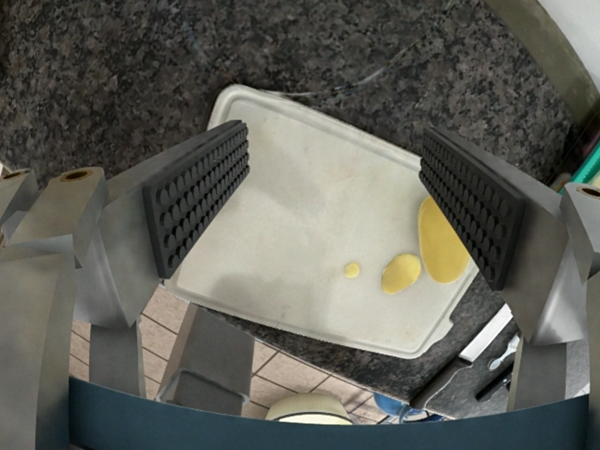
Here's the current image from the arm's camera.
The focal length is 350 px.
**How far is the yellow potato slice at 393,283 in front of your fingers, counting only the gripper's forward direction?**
Around 21.6 centimetres forward.

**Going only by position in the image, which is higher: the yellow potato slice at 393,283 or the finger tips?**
The finger tips are higher in the image.

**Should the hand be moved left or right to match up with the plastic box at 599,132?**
Right!

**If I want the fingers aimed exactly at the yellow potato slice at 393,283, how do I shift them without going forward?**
Move 7.3 centimetres to the right and 21.3 centimetres down to align with the yellow potato slice at 393,283.

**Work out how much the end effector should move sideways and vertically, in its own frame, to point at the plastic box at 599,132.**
In the gripper frame, pointing the fingers straight at the plastic box at 599,132 calls for a shift of 33.1 centimetres to the right and 1.4 centimetres down.

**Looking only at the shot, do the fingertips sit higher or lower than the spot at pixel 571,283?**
The fingertips are higher in the shot.

